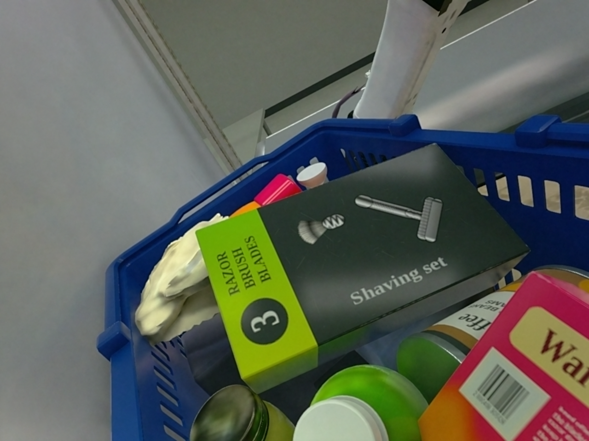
Prompt: Of the two, pixel <520, 283> and pixel <41, 429>, which is closest to the camera?
Response: That would be pixel <520, 283>.

Prompt: What's the distance to pixel <391, 232> from the camera position?
Response: Around 22.8 cm.

Prompt: Which has the larger depth value, pixel <284, 435> or pixel <450, 60>?
Response: Pixel <450, 60> sits farther back.

Prompt: Give me the depth of pixel <151, 247>.
Response: About 37.8 cm from the camera.

Prompt: Please give distance of pixel <151, 247> from pixel <41, 429>.
Response: Looks like 17.1 cm.

Prompt: Guess how far pixel <474, 40> is from the lens.
Response: Pixel <474, 40> sits about 103.3 cm away.

